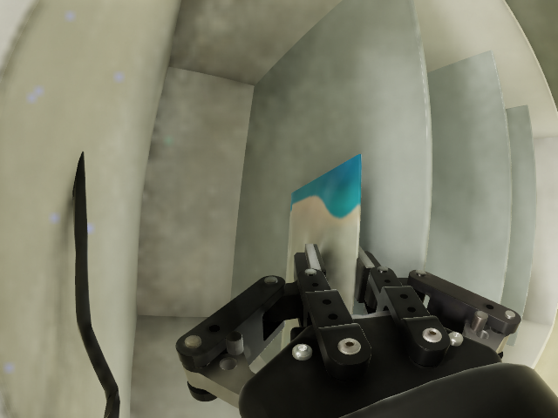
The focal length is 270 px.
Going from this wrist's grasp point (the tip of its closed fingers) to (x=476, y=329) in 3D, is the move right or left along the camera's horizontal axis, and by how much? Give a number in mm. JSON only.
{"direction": "right", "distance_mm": 45}

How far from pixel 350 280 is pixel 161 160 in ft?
1.14

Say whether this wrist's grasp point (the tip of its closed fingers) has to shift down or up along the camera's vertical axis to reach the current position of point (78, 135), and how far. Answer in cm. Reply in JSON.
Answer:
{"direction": "up", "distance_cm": 5.2}

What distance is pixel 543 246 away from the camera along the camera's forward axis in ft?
1.23

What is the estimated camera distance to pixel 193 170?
0.41 metres

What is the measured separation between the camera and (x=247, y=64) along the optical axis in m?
0.37

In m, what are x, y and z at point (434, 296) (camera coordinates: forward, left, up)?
(0.101, -0.069, -0.039)

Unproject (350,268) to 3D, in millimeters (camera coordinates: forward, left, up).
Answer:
(142, -39, -33)

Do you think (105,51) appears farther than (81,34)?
Yes

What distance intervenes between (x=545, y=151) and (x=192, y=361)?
0.71 meters

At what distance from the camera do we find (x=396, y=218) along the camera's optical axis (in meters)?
0.15

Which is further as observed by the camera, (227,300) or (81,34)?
(227,300)

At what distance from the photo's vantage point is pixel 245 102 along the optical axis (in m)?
0.44

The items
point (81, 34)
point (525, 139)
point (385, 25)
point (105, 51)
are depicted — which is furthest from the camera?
point (525, 139)

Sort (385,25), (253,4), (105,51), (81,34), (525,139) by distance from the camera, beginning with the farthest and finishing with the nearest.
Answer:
1. (525,139)
2. (253,4)
3. (385,25)
4. (105,51)
5. (81,34)

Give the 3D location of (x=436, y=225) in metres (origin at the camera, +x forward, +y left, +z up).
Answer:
(0.298, -0.198, -0.021)

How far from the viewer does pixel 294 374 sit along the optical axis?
64 mm

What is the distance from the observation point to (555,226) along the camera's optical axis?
35.0cm

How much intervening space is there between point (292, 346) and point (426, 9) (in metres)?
0.32

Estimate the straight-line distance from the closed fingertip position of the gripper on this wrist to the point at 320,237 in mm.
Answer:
18

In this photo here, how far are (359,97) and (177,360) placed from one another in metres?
0.32

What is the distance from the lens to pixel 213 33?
0.29 m

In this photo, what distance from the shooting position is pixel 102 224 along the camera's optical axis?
10.6 cm

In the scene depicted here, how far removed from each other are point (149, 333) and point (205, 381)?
1.008 feet

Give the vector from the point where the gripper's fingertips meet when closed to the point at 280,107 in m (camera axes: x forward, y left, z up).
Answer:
(0.160, 0.031, 0.161)

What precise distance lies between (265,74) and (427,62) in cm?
25.0

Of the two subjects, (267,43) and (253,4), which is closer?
(253,4)
